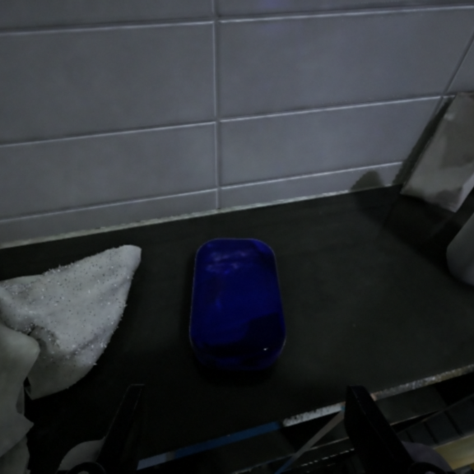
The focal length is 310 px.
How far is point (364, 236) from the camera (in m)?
0.325
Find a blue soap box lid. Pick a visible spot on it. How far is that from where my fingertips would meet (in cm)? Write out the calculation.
Where the fingertips would meet: pixel (243, 383), depth: about 14.7 cm
Blue soap box lid: pixel (247, 304), depth: about 23.1 cm
Ahead = object depth - fingertip depth = 23.1 - 14.7 = 8.4 cm
Right of the fingertips: about 0.8 cm
Down from the fingertips: about -2.0 cm
Total distance = sqrt(ahead^2 + right^2 + down^2) = sqrt(8.4^2 + 0.8^2 + (-2.0)^2) = 8.7 cm
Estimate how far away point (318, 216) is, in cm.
34.6
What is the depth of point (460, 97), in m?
0.300
